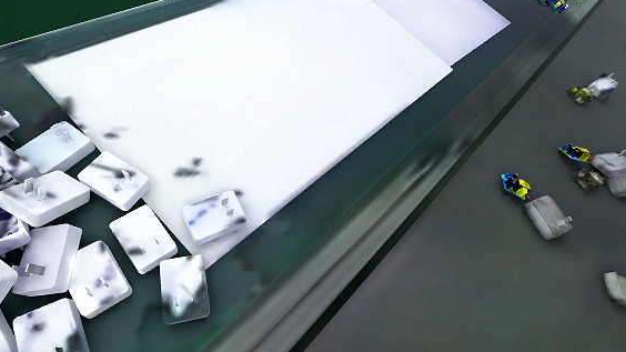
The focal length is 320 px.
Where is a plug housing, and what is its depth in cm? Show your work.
Position in the image: (47, 147)
Opposite edges: (43, 132), (67, 168)
Apparent size = √((67 − 43)² + (168 − 132)²) = 43 px
Real size ≈ 4.2 cm
Depth = focal length × real size / apparent size = 320 × 4.2 / 43 = 31.3 cm
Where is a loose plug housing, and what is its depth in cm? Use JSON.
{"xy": [53, 335], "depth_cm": 23.9}
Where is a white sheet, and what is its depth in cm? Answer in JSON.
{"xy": [302, 63], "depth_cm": 46.3}
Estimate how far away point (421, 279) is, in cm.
35.9
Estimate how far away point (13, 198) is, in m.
0.253
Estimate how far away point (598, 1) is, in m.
0.895
